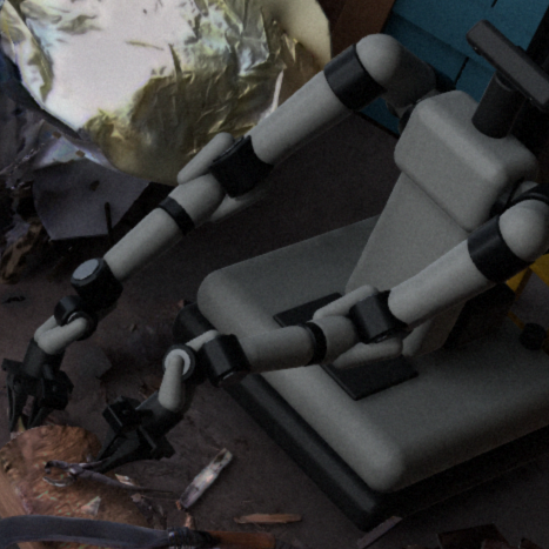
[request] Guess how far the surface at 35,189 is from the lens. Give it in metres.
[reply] Approx. 4.76 m
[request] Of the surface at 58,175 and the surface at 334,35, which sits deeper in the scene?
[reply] The surface at 334,35
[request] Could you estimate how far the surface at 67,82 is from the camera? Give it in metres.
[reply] Approx. 4.63 m
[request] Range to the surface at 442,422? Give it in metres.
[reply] Approx. 4.69 m
